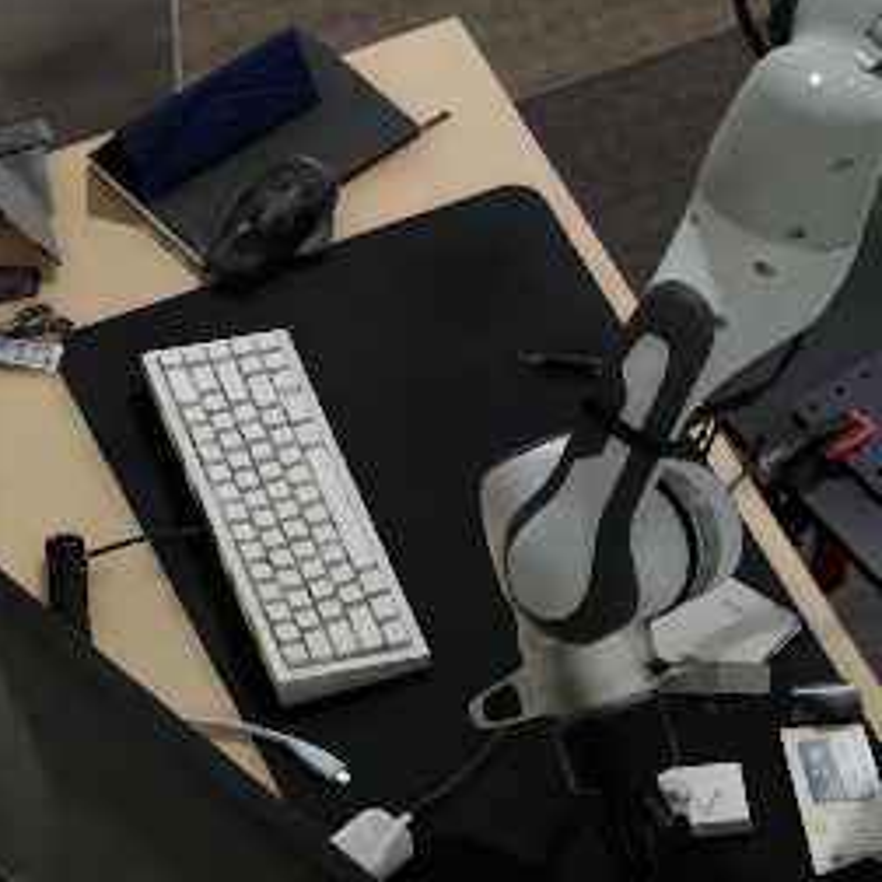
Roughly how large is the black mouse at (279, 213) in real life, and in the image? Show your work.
Physical size ≈ 11.0 cm
Opposite edges: (210, 244), (339, 188)
Size in pixels = √((339 - 210)² + (244 - 188)²) = 141 px
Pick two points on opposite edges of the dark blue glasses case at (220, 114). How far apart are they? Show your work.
Physical size ≈ 17.2 cm
Opposite edges: (119, 176), (307, 63)
Size in pixels = √((307 - 119)² + (176 - 63)²) = 219 px
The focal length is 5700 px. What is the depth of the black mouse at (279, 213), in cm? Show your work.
Distance = focal length · physical size / size in pixels = 5700 · 11.0 / 141 = 444.7 cm
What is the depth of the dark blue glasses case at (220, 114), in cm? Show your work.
Distance = focal length · physical size / size in pixels = 5700 · 17.2 / 219 = 447.7 cm
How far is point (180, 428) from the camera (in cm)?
420.5
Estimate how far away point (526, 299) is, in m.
4.301
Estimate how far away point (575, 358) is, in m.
4.246
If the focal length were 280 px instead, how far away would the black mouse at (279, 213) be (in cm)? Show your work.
Distance = focal length · physical size / size in pixels = 280 · 11.0 / 141 = 21.8 cm
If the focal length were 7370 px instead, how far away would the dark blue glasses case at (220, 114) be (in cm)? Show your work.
Distance = focal length · physical size / size in pixels = 7370 · 17.2 / 219 = 578.8 cm
